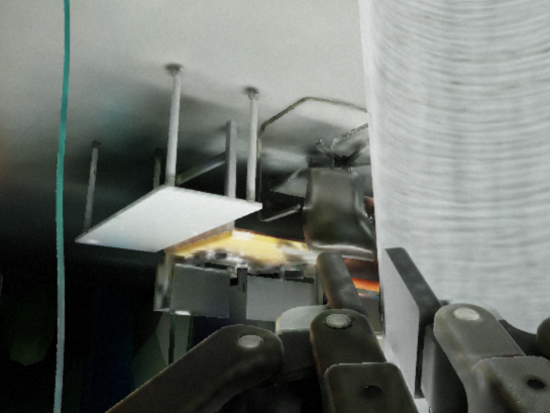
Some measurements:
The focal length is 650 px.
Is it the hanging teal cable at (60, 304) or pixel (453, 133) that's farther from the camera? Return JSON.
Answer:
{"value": "hanging teal cable at (60, 304)"}
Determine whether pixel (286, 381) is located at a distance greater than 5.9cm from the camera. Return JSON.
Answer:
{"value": true}
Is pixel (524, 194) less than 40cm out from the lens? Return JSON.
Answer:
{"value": true}
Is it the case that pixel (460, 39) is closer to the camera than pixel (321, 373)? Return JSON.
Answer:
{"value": false}
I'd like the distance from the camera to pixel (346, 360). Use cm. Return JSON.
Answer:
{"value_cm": 11.3}
